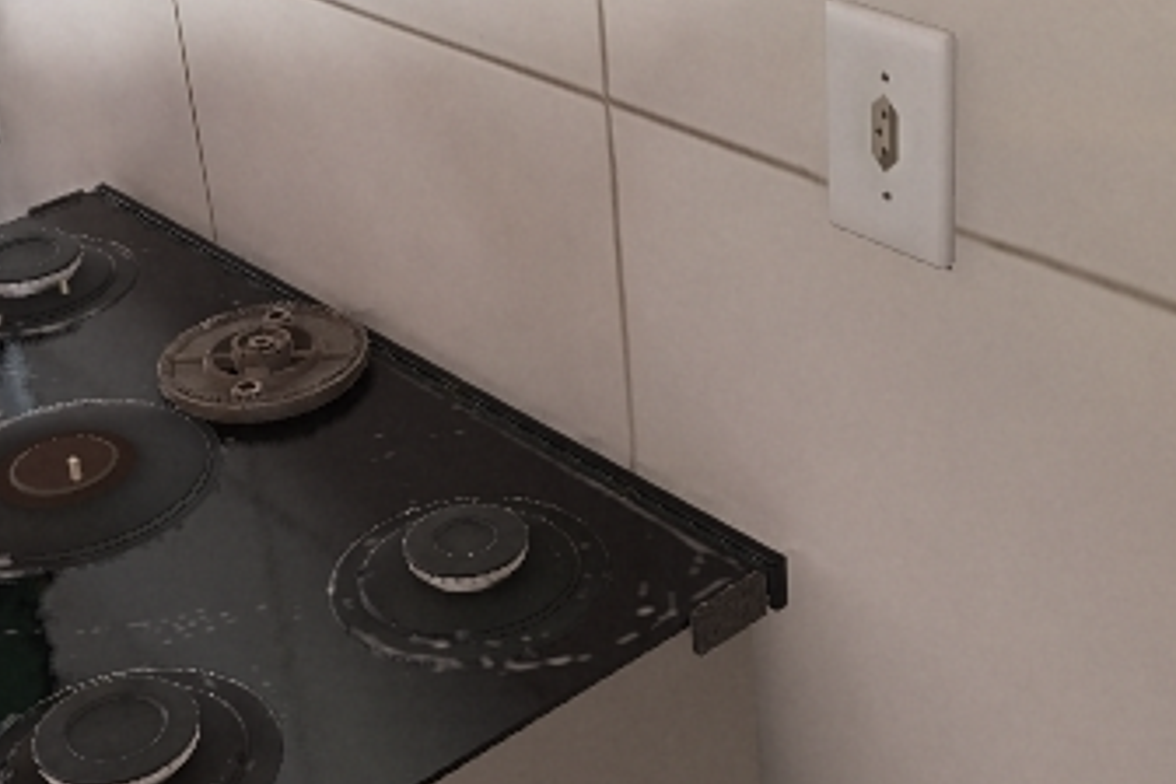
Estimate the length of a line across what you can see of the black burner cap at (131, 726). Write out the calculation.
Physical span ≈ 8.1 cm
Endpoints: (35, 759), (195, 706)
Apparent span = √((195 - 35)² + (759 - 706)²) = 169 px
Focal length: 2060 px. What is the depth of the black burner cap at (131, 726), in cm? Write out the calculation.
Depth = focal length · physical span / apparent span = 2060 · 8.1 / 169 = 98.7 cm
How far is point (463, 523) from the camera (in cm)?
117.4
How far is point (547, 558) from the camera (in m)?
1.165
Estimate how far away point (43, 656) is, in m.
1.134
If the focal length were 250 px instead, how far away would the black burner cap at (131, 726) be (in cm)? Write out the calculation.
Depth = focal length · physical span / apparent span = 250 · 8.1 / 169 = 12.0 cm
